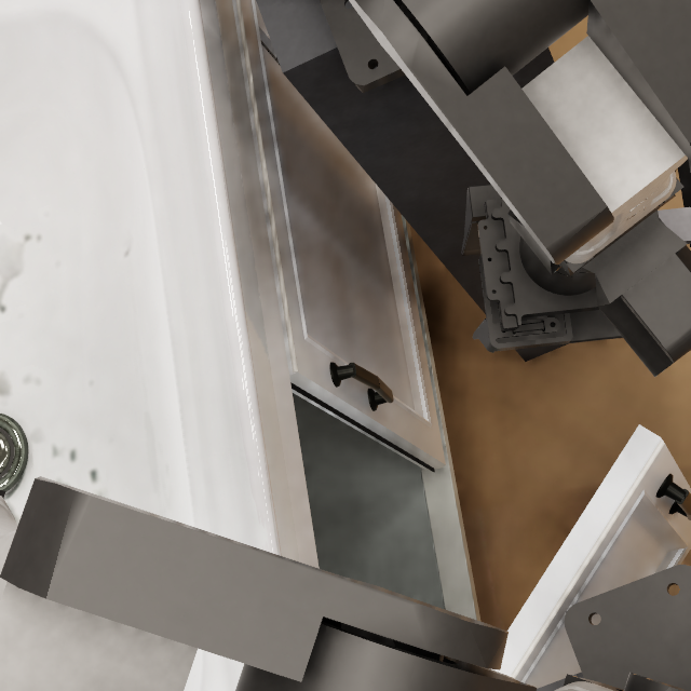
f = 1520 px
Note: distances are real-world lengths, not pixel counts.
The spot at pixel [63, 580] and the spot at pixel [523, 466] are 122 centimeters apart.
The spot at pixel [474, 283] is at a depth of 129 centimeters.
For the spot at pixel [663, 95] versus the spot at pixel [63, 580], closer to the camera is the spot at pixel [63, 580].
Measured from the camera, the spot at pixel [489, 231] is 92 centimeters away.
